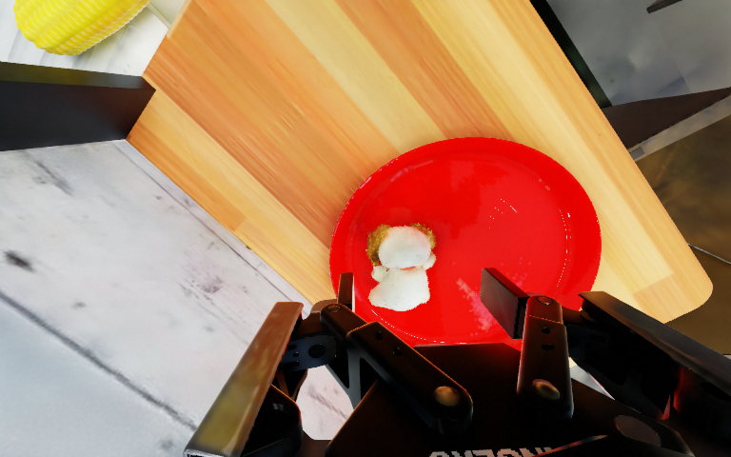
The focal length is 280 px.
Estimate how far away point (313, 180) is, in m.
0.202
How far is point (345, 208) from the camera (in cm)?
18.6
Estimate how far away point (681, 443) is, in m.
0.062
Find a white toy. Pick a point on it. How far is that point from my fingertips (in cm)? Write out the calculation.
Where the fingertips would meet: pixel (414, 278), depth ~ 17.1 cm
White toy: pixel (407, 247), depth ~ 17.2 cm
Forward = object depth - fingertip depth = 17.2 - 17.1 = 0.1 cm
Right of the fingertips ~ -0.3 cm
Down from the fingertips ~ -1.9 cm
Total distance = sqrt(forward**2 + right**2 + down**2) = sqrt(0.1**2 + (-0.3)**2 + (-1.9)**2) = 1.9 cm
